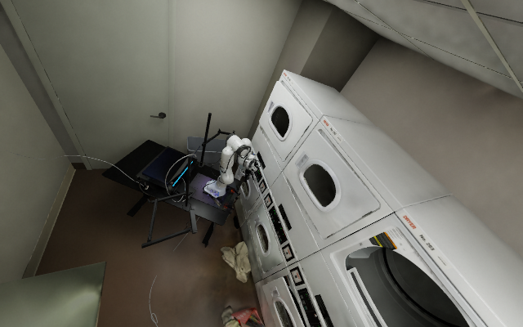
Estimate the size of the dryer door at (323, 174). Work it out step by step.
Physical size ≈ 58.2 cm
Edges: (304, 142), (352, 222)
Size in pixels = √((352 − 304)² + (222 − 142)²) = 93 px
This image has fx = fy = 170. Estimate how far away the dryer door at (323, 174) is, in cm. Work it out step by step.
Distance = focal length × physical size / size in pixels = 170 × 58.2 / 93 = 106.4 cm
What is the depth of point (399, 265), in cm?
128.8
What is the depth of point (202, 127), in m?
2.344
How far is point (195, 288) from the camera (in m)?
1.859
